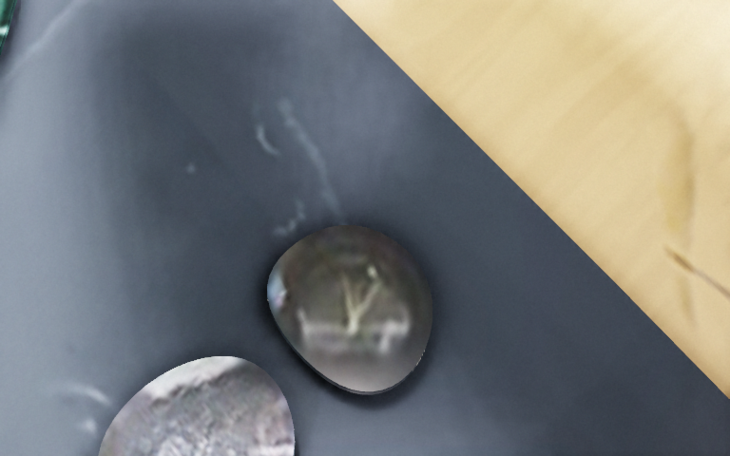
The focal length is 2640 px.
Operator: How far is it from the spot at pixel column 415, row 38 over to the dark round watch at column 377, row 323 (inches)?
Robot: 2.5 in
Operator: From the camera, how far is the spot at pixel column 469, row 241 (inches)?
Robot: 21.5 in
Operator: How far into the scene is the dark round watch at column 377, row 323, counting from the camera (inches)?
Robot: 21.0 in
Operator: Depth estimate for the spot at pixel column 394, row 419, please. In inches, please.
Robot: 21.3 in
Operator: Determine whether the spot at pixel column 374, row 25 is located at a distance greater than 40 in from the camera. Return a boolean.
Robot: False
Operator: Give me the depth of the spot at pixel column 415, row 38. In inches, please.
Robot: 21.9 in
